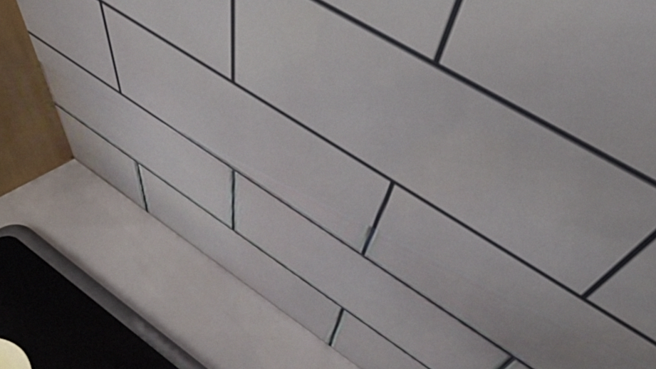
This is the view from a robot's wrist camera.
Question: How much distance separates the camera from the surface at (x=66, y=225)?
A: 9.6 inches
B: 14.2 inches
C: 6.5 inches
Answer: A: 9.6 inches

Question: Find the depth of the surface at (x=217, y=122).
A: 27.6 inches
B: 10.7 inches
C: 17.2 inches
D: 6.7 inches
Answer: D: 6.7 inches

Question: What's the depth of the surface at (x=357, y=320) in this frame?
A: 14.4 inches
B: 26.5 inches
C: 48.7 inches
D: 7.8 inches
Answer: D: 7.8 inches

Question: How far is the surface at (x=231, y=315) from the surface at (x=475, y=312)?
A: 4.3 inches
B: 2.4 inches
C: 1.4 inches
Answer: A: 4.3 inches

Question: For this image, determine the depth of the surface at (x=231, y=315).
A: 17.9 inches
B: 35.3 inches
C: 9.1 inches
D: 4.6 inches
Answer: C: 9.1 inches

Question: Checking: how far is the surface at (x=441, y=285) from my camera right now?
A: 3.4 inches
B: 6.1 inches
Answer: B: 6.1 inches

